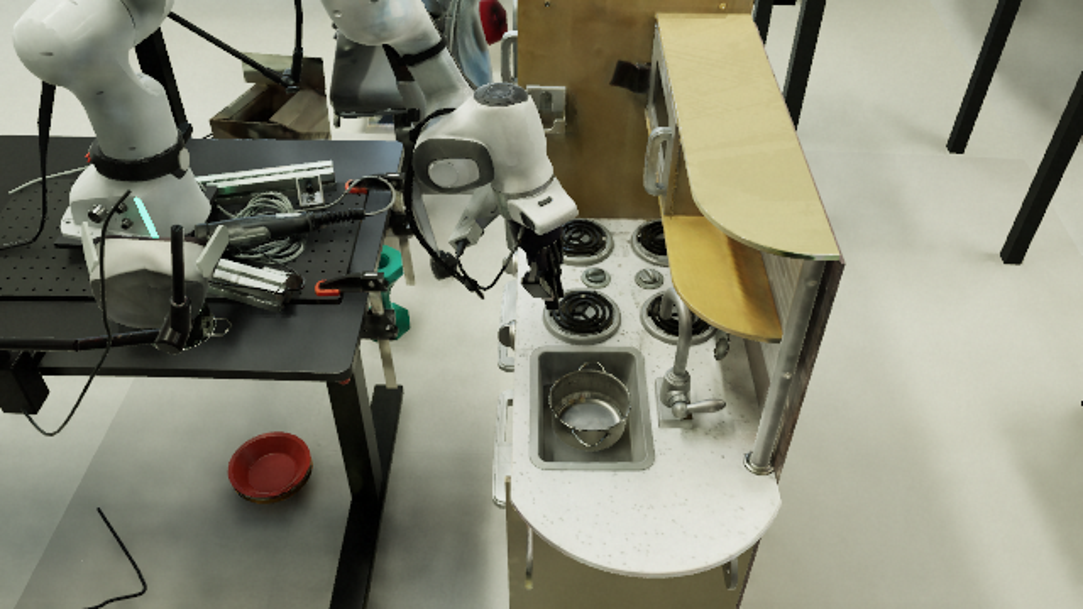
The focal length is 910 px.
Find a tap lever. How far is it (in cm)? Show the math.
Position in the image: (684, 410)
Opposite edges: (672, 408), (719, 399)
Span in pixels = sqrt((719 - 672)**2 + (408 - 399)**2) = 48 px
Real span ~ 7.0 cm
Distance = focal length * real span / span in pixels = 910 * 7.0 / 48 = 132.7 cm
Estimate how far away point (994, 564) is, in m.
1.869
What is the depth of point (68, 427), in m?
2.110
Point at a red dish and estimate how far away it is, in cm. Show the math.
Position in the image: (269, 460)
Opposite edges: (228, 464), (309, 464)
Span in pixels = 309 - 228 = 81 px
Real span ~ 17.4 cm
Distance = focal length * real span / span in pixels = 910 * 17.4 / 81 = 195.5 cm
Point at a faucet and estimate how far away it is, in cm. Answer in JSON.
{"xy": [687, 325], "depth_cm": 130.9}
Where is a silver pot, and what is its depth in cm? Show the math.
Position in the image: (581, 423)
Opposite edges: (559, 379), (619, 438)
Span in pixels = sqrt((619 - 559)**2 + (438 - 379)**2) = 84 px
Real span ~ 13.5 cm
Distance = focal length * real span / span in pixels = 910 * 13.5 / 84 = 146.2 cm
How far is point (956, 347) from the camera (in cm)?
232.9
